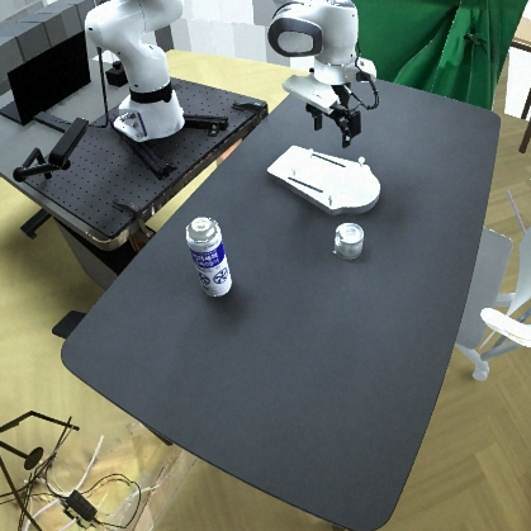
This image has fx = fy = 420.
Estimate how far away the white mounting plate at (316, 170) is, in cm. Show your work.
Physical size ≈ 27.8 cm
Opposite edges: (267, 172), (378, 191)
Size in the image = sqrt((378 - 267)^2 + (191 - 172)^2) = 113 px
Depth = focal length * physical size / size in the image = 420 * 27.8 / 113 = 103.3 cm
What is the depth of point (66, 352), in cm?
73.6
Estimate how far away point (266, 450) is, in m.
0.621
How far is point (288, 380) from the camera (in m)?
0.706
